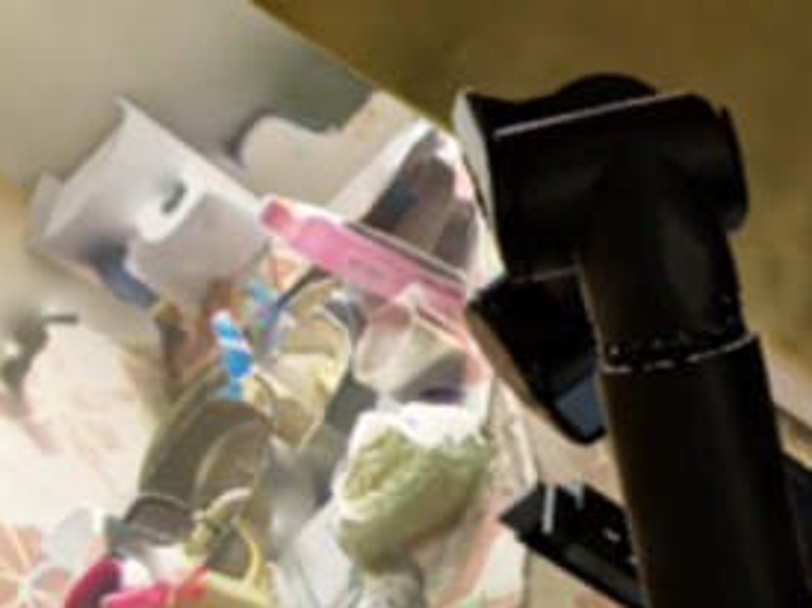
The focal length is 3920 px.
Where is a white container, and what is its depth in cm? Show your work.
Pixel: (181, 264)
Endpoints: (76, 172), (274, 318)
Span in pixels = √((274 − 76)² + (318 − 172)²) = 246 px
Actual span ≈ 24.0 cm
Depth = focal length × actual span / span in pixels = 3920 × 24.0 / 246 = 382.4 cm
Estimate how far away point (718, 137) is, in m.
1.949
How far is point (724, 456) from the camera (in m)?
1.930
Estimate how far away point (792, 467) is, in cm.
233.2
